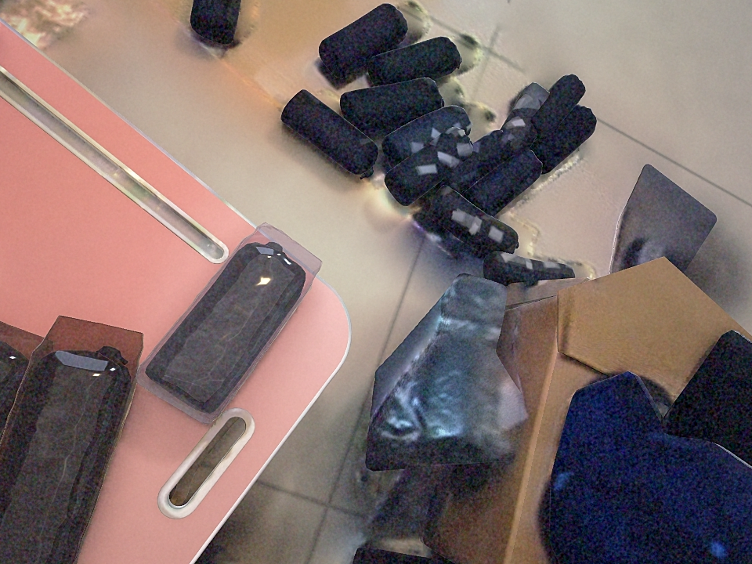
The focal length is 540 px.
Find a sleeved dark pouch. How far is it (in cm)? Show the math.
Position in the image: (261, 284)
Edges: (170, 403), (292, 239)
Size in pixels = √((292 − 170)² + (403 − 239)²) = 204 px
Actual size ≈ 17.8 cm
Distance = focal length × actual size ÷ size in pixels = 540 × 17.8 ÷ 204 = 47.1 cm
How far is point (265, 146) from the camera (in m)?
0.828
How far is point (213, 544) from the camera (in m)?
0.702
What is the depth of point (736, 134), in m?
1.158
